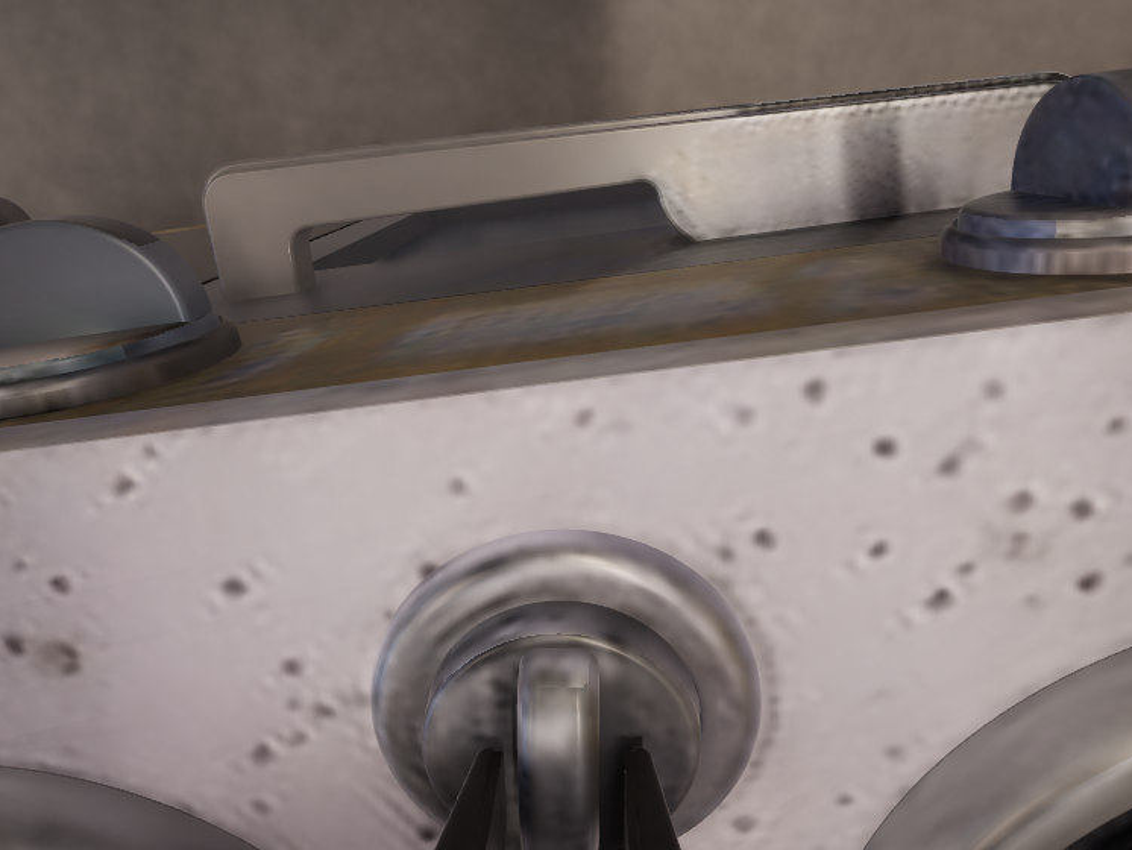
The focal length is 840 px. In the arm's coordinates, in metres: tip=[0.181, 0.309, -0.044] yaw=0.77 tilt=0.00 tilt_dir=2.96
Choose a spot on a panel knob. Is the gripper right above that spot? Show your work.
Panel knob: at (1094, 131)
Where the gripper would land: (566, 767)
Offset right in the picture ≈ 0.090 m
Offset up in the picture ≈ 0.077 m
Picture right, in the arm's axes = (cos(yaw), sin(yaw)) = (cos(0.77), sin(0.77)) = (0.718, 0.696)
Picture up, in the arm's axes = (-sin(yaw), cos(yaw)) = (-0.696, 0.718)
Move = offset right * picture right + offset up * picture up = 0.090 * (0.718, 0.696) + 0.077 * (-0.696, 0.718) = (0.011, 0.118) m
Goal = tip + move = (0.181, 0.309) + (0.011, 0.118) = (0.192, 0.427) m
Distance to move = sqrt(0.011^2 + 0.118^2) = 0.119 m
Lined up (within 0.02 m)? 0.119 >= 0.02, so no
